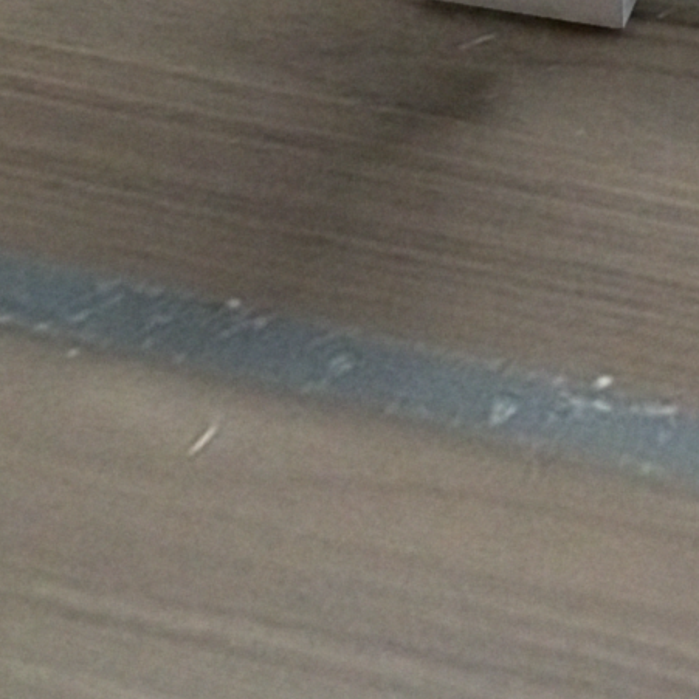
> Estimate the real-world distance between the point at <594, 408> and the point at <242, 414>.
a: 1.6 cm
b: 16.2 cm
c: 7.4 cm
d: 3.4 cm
c
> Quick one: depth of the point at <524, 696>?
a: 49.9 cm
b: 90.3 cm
b
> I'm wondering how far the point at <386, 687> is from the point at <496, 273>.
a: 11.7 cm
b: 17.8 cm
a
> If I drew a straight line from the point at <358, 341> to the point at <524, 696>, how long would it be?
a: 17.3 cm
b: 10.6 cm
b
